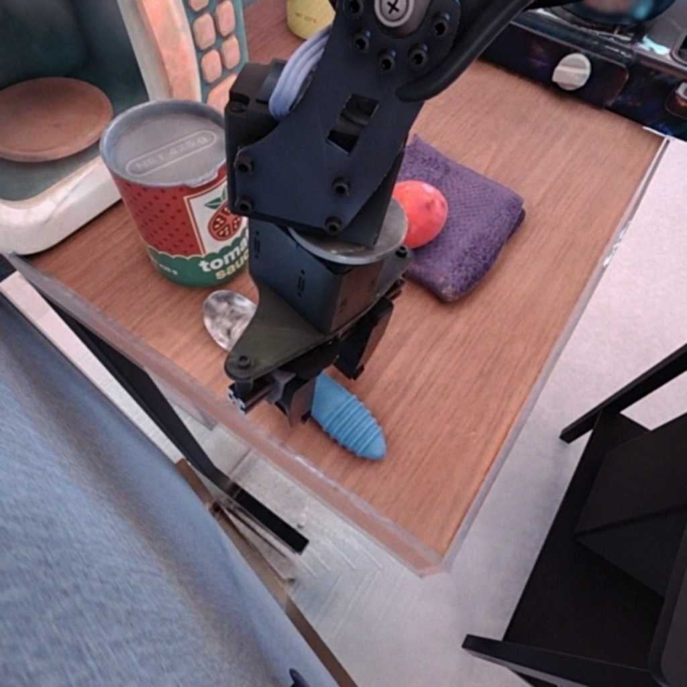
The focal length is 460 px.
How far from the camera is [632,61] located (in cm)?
36.5

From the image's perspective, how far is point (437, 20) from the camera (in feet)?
0.272

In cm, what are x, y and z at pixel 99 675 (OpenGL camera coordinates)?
(-6.0, -8.1, -11.3)

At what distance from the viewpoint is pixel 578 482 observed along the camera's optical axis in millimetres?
785

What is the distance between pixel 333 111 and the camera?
101 millimetres

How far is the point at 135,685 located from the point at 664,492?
25.19 inches

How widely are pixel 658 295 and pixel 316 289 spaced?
135.9 centimetres

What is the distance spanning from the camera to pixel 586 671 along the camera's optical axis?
0.448 metres

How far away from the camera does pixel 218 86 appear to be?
0.336 meters

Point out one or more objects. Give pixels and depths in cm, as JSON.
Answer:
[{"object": "blue handled metal spoon", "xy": [341, 414], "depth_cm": 23.4}]

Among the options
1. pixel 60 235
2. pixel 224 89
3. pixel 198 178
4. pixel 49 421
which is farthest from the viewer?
pixel 224 89

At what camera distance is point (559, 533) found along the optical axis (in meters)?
0.743

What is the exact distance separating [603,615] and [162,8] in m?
0.882

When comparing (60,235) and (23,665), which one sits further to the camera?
(60,235)

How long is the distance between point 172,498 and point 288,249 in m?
0.429

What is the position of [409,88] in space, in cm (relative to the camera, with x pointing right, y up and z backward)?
(1.4, 5.2, -9.4)

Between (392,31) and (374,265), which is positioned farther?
(374,265)

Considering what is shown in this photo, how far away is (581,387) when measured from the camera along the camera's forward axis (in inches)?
42.29
